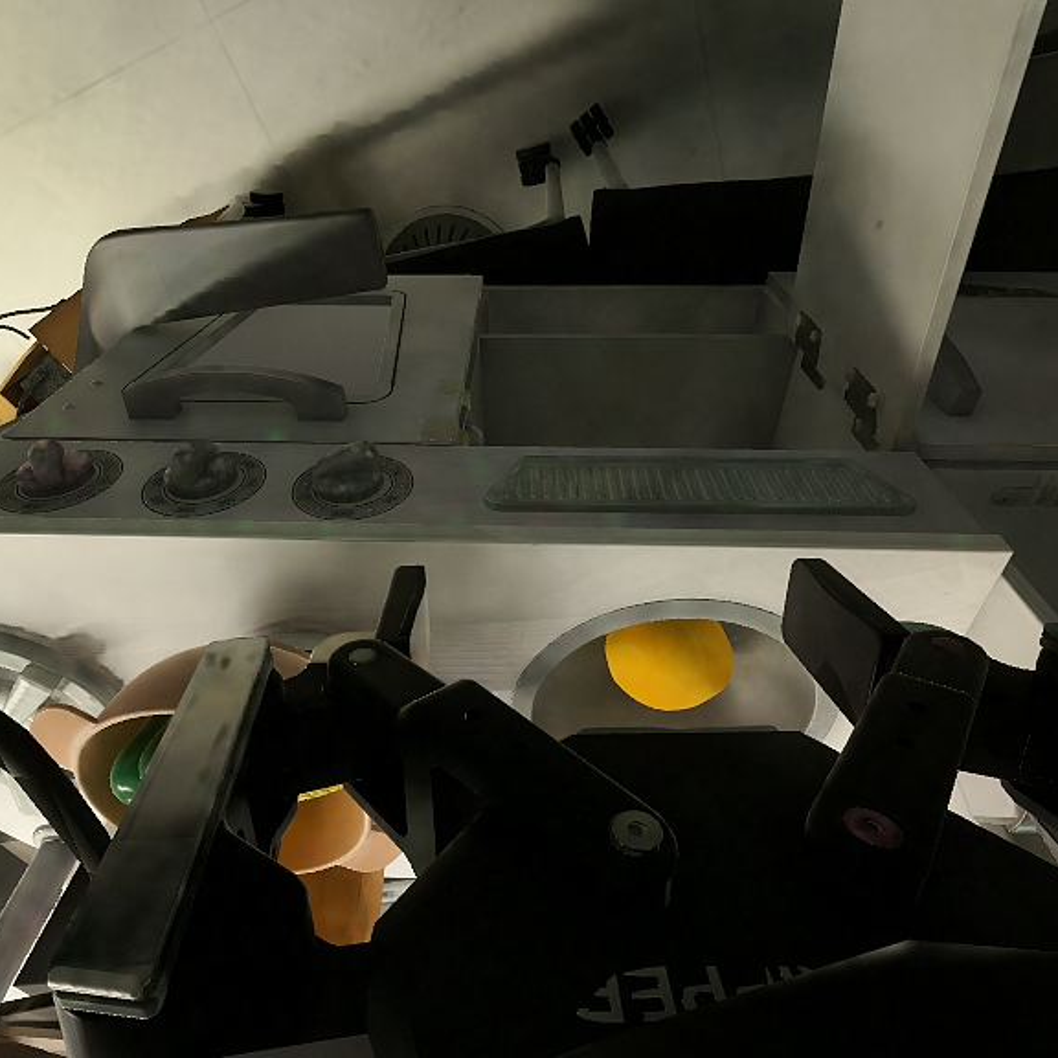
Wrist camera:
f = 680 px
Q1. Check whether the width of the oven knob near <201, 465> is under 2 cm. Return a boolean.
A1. False

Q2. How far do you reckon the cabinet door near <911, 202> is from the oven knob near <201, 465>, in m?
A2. 0.364 m

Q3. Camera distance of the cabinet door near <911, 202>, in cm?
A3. Roughly 32.5 cm from the viewpoint.

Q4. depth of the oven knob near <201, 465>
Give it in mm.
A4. Approximately 326 mm.

